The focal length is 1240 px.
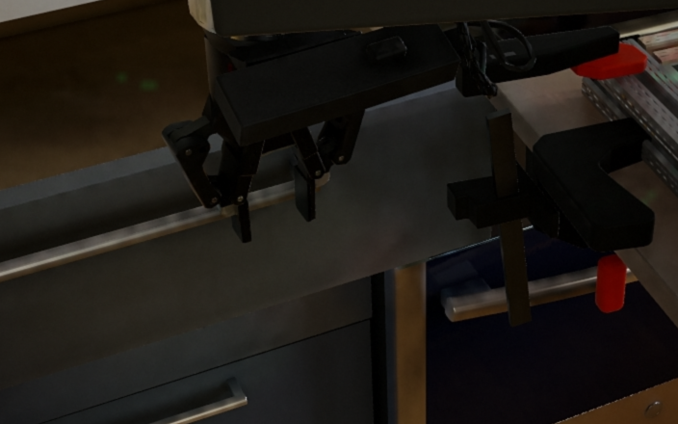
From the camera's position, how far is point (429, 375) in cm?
146.3

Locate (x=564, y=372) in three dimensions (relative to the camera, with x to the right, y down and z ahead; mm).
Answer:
(284, 202, 1565)

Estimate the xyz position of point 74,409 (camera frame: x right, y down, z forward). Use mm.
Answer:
(-285, 212, 1342)

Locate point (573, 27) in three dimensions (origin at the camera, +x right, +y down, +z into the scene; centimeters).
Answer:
(23.6, -18.5, 125.1)

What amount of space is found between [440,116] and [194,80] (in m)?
0.369

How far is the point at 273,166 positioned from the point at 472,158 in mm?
174

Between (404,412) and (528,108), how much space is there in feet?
2.228

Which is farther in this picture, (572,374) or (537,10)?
(572,374)

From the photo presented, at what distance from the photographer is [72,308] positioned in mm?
927

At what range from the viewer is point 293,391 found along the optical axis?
4.804 ft

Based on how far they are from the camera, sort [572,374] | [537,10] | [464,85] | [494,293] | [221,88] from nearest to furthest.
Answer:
1. [537,10]
2. [221,88]
3. [464,85]
4. [494,293]
5. [572,374]

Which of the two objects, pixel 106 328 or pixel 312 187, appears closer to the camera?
pixel 312 187

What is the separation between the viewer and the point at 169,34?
1334mm

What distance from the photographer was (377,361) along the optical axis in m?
1.510

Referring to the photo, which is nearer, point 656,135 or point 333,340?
point 656,135

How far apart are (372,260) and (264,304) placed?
9.6 cm

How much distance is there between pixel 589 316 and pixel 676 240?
787 mm

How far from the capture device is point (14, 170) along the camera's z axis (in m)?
1.139

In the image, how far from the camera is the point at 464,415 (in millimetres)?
1533

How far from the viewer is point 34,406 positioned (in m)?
1.317

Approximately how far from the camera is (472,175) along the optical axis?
101.5 cm

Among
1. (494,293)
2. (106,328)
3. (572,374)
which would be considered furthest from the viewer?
(572,374)

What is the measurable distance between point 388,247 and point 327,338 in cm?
43.7
